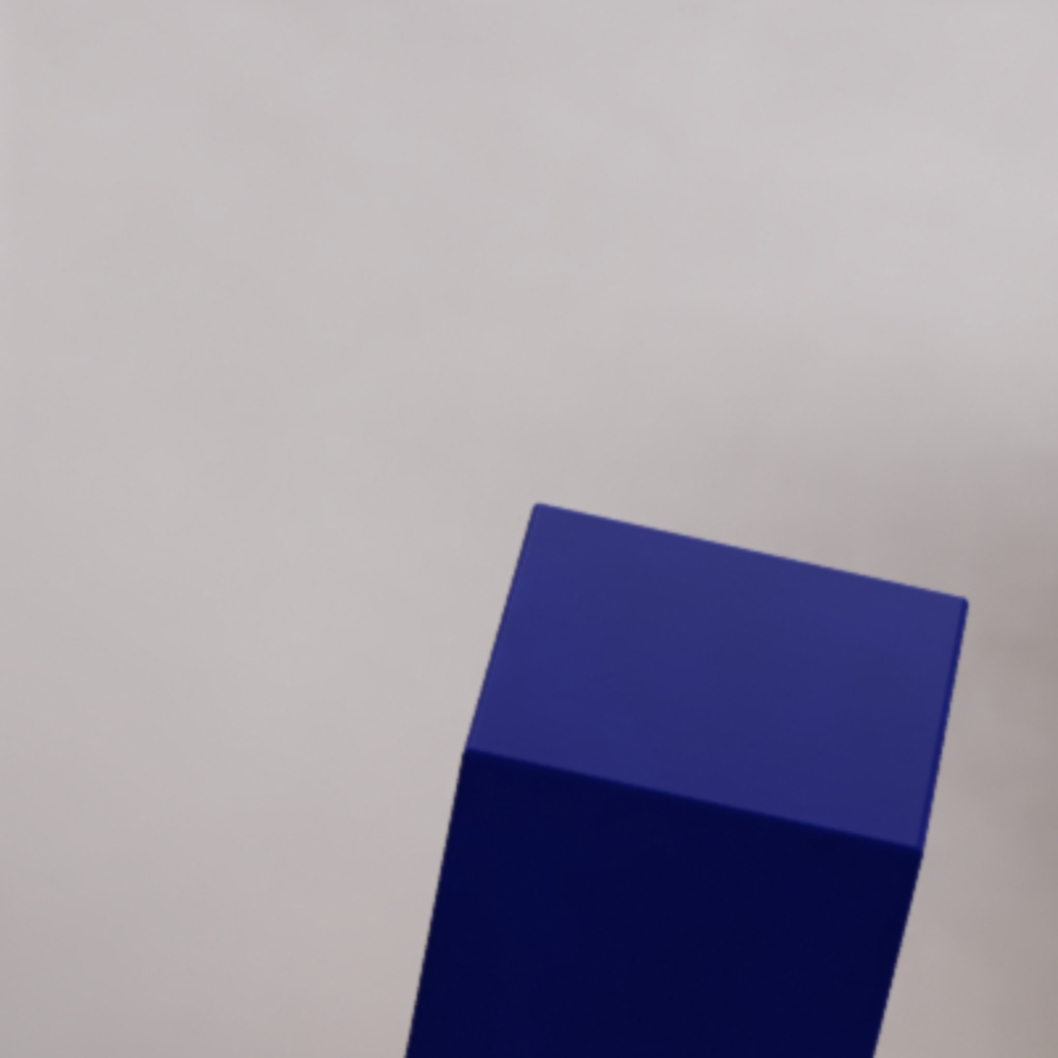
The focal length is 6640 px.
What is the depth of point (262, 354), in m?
1.12
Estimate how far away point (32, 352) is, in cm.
111.1
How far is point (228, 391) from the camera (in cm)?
111.3
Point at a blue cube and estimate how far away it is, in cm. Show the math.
Location: (777, 769)
Opposite edges: (453, 802), (912, 904)
Span in pixels = √((912 - 453)² + (904 - 802)²) = 470 px
True span ≈ 6.0 cm
Distance from the camera = focal length × true span / span in pixels = 6640 × 6.0 / 470 = 84.8 cm
